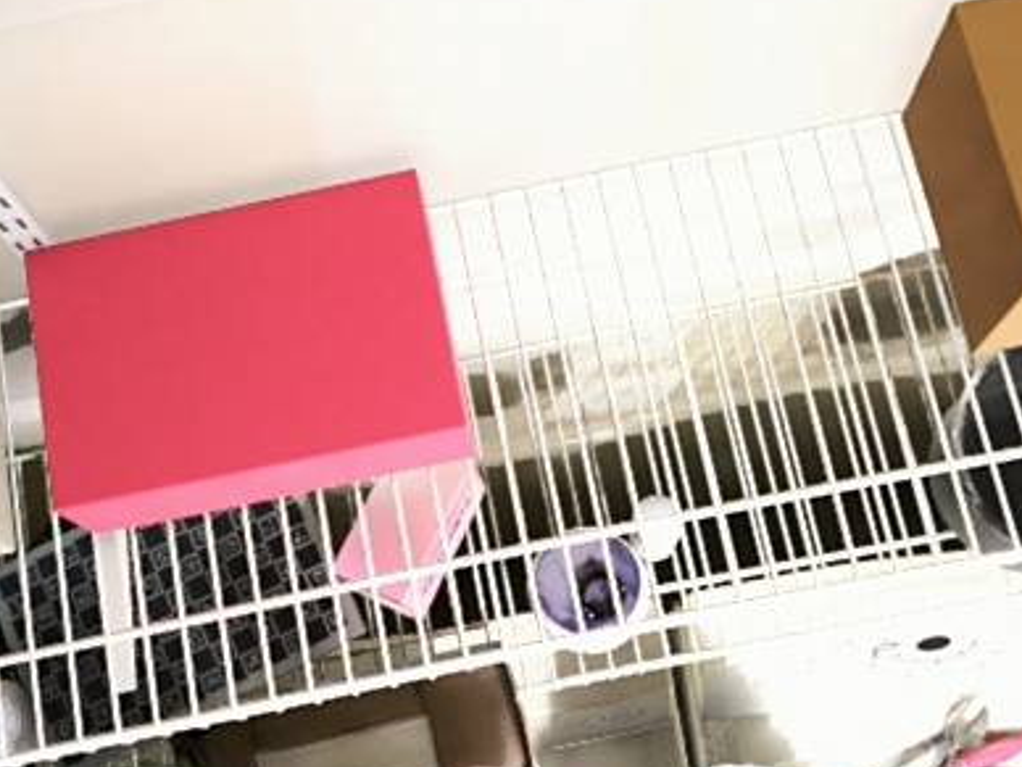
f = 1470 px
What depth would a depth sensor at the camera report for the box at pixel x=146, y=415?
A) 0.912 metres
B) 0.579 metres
A
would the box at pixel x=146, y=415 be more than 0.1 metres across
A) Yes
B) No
A
